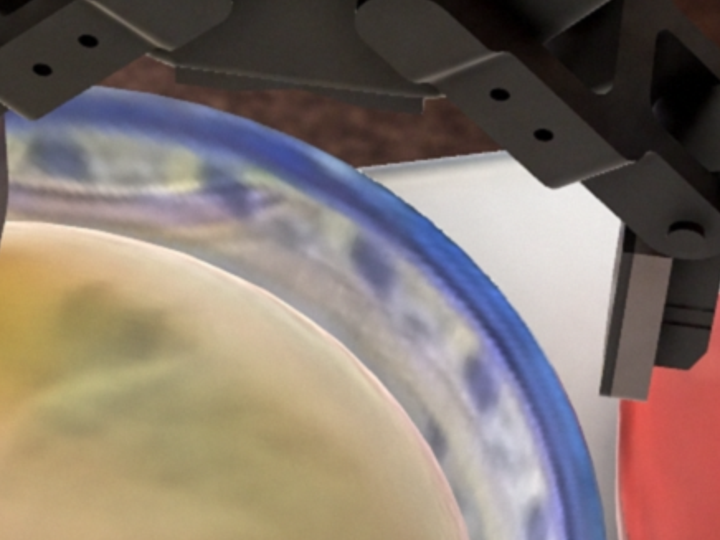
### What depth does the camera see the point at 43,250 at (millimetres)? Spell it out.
six hundred thirty millimetres

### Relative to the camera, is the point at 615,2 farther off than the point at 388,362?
nope

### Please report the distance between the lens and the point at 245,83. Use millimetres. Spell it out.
four hundred seventy-eight millimetres

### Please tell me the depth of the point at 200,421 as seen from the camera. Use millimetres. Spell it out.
six hundred six millimetres

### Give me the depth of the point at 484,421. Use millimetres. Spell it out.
six hundred nineteen millimetres

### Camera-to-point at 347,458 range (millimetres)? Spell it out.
six hundred nine millimetres

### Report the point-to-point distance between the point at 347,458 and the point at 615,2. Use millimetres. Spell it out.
one hundred forty-seven millimetres

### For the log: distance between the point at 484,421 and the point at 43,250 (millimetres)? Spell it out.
seventy-eight millimetres

